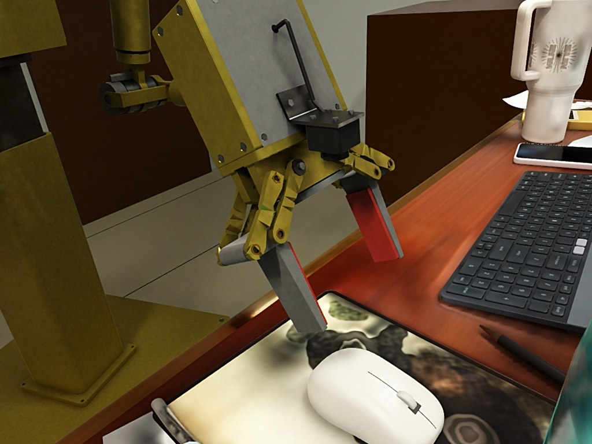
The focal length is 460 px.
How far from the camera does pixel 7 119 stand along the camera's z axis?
749 mm

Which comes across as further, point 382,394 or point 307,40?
point 382,394

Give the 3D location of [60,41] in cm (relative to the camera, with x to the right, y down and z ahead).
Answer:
(-41.3, -31.6, 80.9)

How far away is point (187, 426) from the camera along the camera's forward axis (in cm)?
34.4

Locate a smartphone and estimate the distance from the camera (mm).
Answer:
(580, 161), 706 mm

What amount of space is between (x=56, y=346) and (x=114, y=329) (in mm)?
141

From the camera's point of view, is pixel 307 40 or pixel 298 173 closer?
pixel 298 173

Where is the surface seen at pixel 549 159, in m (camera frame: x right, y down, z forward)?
(0.397, -0.098, 0.724)

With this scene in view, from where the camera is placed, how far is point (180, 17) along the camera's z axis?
9.71 inches

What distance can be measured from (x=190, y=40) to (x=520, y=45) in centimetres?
66.5

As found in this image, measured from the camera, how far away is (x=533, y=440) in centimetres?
31.1

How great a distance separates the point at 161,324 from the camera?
1151mm

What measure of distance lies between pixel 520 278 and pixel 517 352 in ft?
0.32

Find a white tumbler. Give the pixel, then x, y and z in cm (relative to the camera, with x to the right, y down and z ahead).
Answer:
(553, 72), at (41.9, -24.3, 75.2)

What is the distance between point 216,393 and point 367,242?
171mm

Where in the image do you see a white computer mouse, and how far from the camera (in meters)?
(336,390), 0.326 meters

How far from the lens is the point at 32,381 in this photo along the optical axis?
3.261ft

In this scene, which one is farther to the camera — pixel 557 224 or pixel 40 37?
pixel 40 37

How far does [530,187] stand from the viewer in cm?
64.3

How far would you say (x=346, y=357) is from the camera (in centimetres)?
34.8

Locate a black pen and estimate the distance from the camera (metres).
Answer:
(559,377), 0.347 metres
